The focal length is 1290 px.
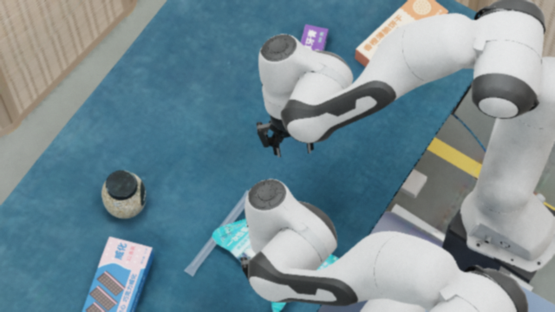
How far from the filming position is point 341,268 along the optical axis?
2124 mm

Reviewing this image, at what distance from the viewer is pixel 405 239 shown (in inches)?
81.49

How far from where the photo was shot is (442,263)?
6.613 ft

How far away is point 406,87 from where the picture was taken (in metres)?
2.275

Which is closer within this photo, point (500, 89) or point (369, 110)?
point (500, 89)

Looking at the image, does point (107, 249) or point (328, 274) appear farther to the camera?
point (107, 249)

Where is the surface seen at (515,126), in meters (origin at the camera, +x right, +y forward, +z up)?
(0.431, 2.333, 0.053)

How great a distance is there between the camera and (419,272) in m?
2.007

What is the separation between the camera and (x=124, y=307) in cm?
267.7

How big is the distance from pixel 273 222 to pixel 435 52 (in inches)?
16.39

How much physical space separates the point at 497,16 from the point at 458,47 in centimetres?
9.6

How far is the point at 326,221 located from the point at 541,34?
0.497 metres

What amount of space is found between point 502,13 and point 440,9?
0.794 m

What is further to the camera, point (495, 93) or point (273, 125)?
point (273, 125)

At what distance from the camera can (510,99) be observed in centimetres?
214.5

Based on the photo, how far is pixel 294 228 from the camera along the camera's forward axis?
7.471ft

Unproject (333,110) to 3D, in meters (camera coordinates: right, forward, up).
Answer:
(0.101, 2.332, 0.082)
